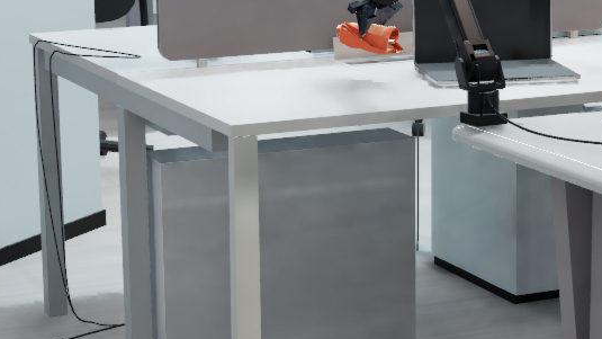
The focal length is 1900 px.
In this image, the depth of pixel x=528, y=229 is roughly 506cm.
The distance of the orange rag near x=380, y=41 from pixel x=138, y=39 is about 94cm.
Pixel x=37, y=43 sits 483cm from the camera.
